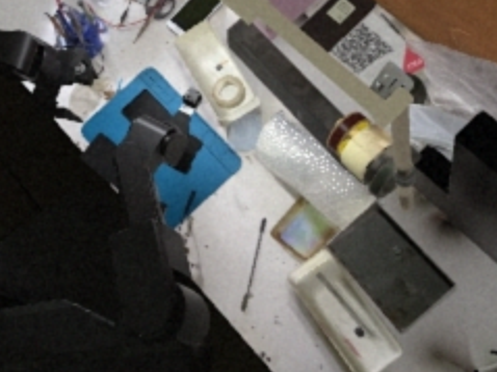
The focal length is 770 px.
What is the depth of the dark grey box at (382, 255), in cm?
120.9
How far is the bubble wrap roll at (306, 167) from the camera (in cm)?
139.6
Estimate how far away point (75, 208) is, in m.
2.122
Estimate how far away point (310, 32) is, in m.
1.502
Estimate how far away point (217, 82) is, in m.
1.514
